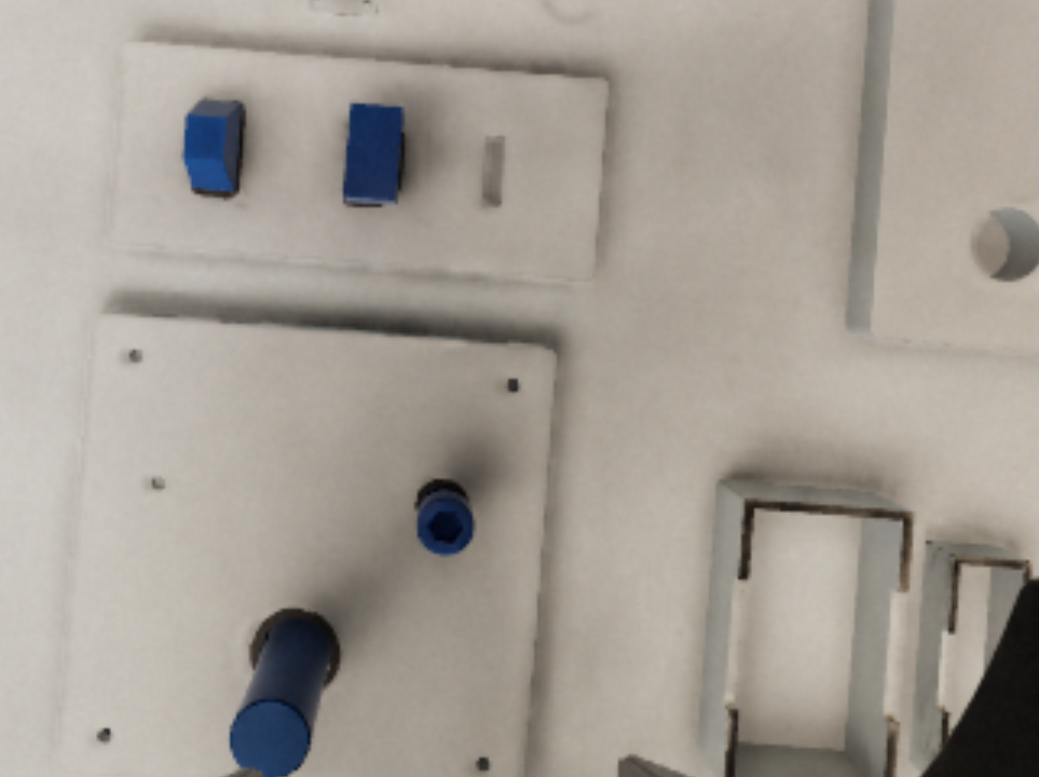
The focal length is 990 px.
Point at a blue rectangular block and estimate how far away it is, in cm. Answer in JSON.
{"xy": [364, 144], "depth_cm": 22.0}
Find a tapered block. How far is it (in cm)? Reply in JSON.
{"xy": [215, 160], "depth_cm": 21.9}
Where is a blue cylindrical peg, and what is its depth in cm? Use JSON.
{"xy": [273, 743], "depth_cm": 19.3}
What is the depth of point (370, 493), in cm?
23.5
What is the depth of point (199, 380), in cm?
23.5
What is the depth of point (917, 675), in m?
0.244
